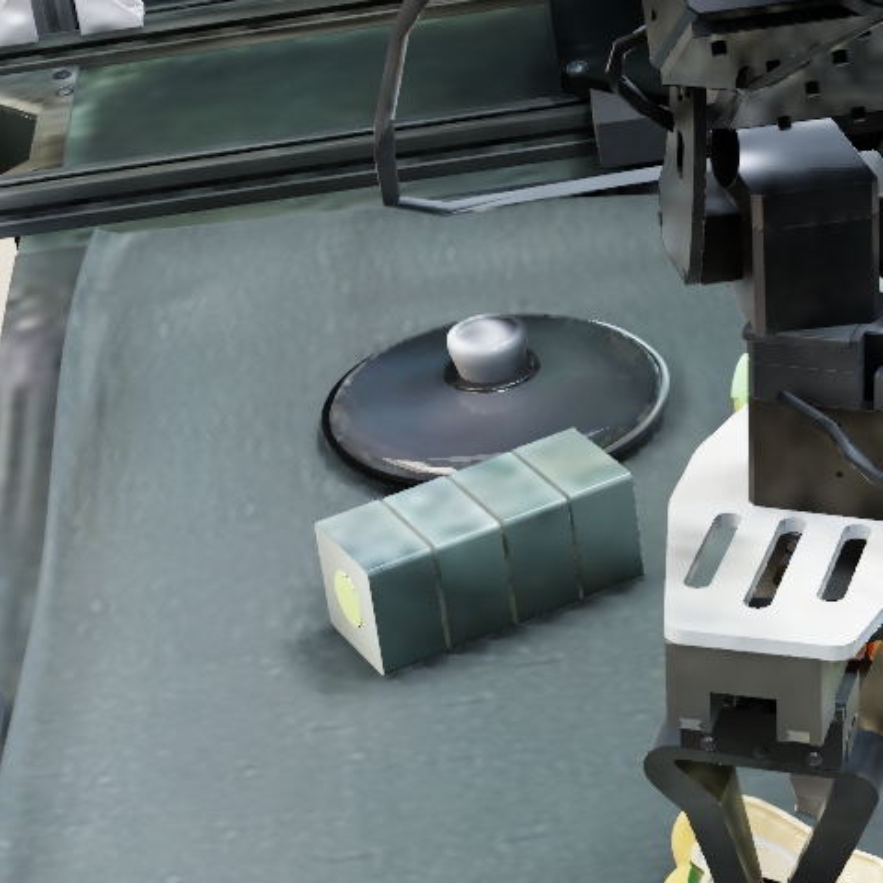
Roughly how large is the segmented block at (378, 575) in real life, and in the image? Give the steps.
Physical size ~ 5.2 cm
Opposite edges: (367, 504), (395, 671)
Apparent size = sqrt((395 - 367)**2 + (671 - 504)**2) = 169 px
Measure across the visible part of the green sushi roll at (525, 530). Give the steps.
Physical size ~ 5.1 cm
Opposite edges: (492, 458), (561, 606)
Apparent size = sqrt((561 - 492)**2 + (606 - 458)**2) = 163 px
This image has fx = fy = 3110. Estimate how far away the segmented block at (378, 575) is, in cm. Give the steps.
Depth = focal length * physical size / apparent size = 3110 * 5.2 / 169 = 95.7 cm
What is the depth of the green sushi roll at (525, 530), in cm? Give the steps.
Depth = focal length * physical size / apparent size = 3110 * 5.1 / 163 = 97.3 cm
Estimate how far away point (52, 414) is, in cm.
111.8
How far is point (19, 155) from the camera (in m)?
1.466
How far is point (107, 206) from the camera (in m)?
1.254
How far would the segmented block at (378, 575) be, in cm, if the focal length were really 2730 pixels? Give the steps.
Depth = focal length * physical size / apparent size = 2730 * 5.2 / 169 = 84.0 cm
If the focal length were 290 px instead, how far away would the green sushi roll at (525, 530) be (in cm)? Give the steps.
Depth = focal length * physical size / apparent size = 290 * 5.1 / 163 = 9.1 cm
